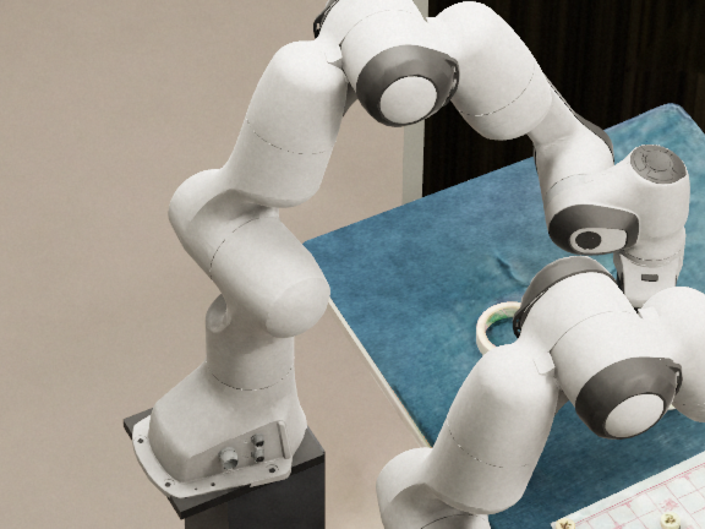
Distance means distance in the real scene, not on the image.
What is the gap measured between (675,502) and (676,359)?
0.692 metres

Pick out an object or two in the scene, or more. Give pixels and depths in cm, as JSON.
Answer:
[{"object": "masking tape roll", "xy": [482, 321], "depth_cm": 442.4}]

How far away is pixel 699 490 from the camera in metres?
4.260

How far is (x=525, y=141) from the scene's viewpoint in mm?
5169

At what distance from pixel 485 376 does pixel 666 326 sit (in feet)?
0.668

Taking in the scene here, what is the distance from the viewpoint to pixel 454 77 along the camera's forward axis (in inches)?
152.82

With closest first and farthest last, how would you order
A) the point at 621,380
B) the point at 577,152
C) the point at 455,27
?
the point at 621,380, the point at 455,27, the point at 577,152

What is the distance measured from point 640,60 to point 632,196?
0.822 m

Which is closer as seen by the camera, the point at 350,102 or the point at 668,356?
the point at 668,356

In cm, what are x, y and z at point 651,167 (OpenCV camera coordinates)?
(36.6, -11.9, 410.3)

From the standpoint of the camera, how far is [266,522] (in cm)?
434.8

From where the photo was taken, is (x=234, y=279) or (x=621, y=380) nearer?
(x=621, y=380)

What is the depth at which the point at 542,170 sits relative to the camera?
13.733 feet

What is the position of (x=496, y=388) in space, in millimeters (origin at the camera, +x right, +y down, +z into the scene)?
(152, 132, 3557)

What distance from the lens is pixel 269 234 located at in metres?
4.018

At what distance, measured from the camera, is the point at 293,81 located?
3.876m

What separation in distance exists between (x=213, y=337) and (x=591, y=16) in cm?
103.0

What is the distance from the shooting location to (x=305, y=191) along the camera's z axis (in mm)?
3962
